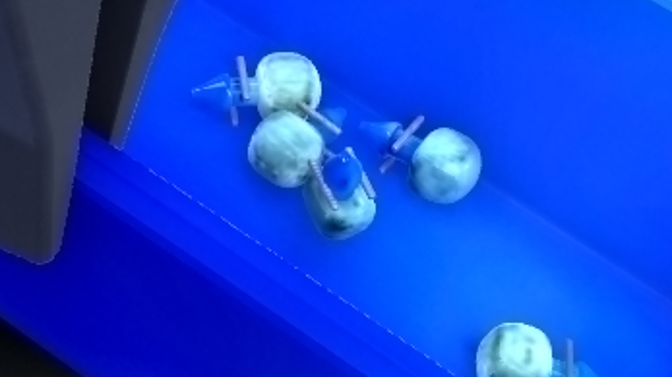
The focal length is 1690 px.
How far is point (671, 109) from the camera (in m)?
0.278
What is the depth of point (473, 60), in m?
0.296
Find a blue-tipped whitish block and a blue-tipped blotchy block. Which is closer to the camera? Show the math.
Blue-tipped whitish block: pixel (295, 80), depth ≈ 30.3 cm
Blue-tipped blotchy block: pixel (510, 376), depth ≈ 27.5 cm
Comparison: 27.5 < 30.3
Answer: blue-tipped blotchy block
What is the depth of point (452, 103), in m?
0.304
